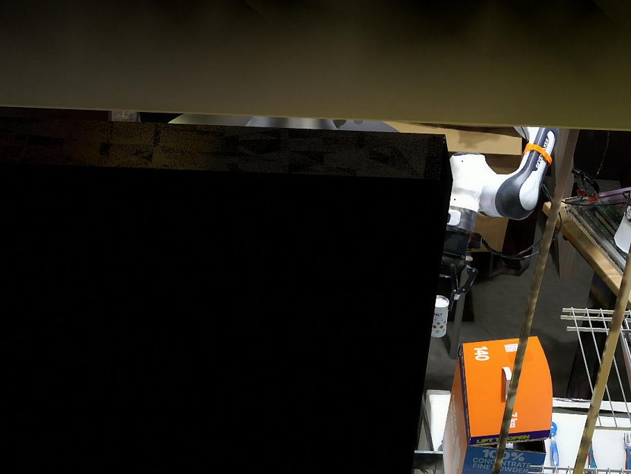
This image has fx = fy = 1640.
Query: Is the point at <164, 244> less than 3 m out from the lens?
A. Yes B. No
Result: A. Yes
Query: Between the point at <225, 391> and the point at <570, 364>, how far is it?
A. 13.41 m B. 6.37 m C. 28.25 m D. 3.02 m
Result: D. 3.02 m
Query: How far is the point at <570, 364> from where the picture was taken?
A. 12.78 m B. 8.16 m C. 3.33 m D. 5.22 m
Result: D. 5.22 m
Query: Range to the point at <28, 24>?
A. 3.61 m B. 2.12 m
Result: B. 2.12 m
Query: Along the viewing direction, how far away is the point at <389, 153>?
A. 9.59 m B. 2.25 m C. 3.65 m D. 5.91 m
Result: B. 2.25 m
